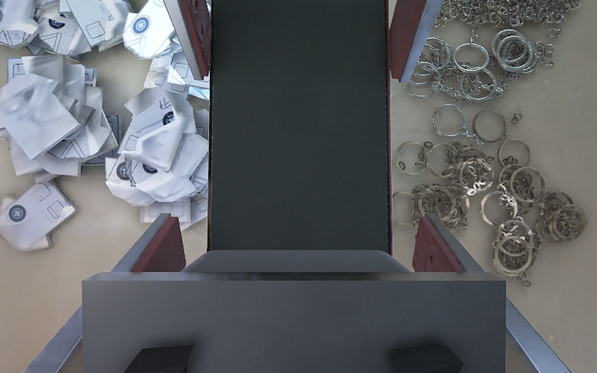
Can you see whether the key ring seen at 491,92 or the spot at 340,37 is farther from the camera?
key ring seen at 491,92
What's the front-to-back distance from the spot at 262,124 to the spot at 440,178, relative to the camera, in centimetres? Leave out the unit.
12.0
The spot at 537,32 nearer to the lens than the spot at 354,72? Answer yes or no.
No.
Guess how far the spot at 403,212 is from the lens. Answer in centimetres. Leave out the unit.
24.9
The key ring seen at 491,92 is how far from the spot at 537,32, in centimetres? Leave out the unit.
6.7
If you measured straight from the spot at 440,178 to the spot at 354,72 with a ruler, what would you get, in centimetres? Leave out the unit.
15.0
